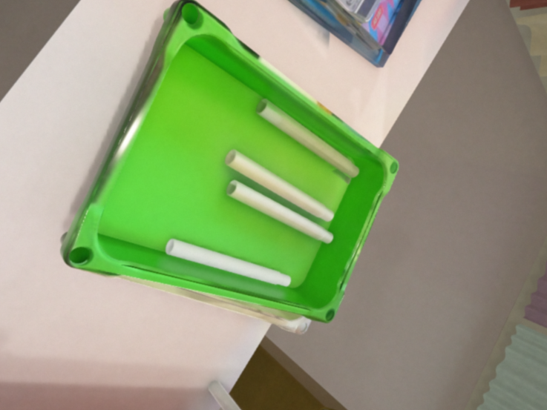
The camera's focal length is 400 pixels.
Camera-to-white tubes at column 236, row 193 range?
561 mm
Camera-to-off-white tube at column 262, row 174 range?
578 mm
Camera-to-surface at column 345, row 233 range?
695 mm
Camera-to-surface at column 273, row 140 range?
603 mm
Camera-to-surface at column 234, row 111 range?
552 mm
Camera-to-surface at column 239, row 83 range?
545 mm
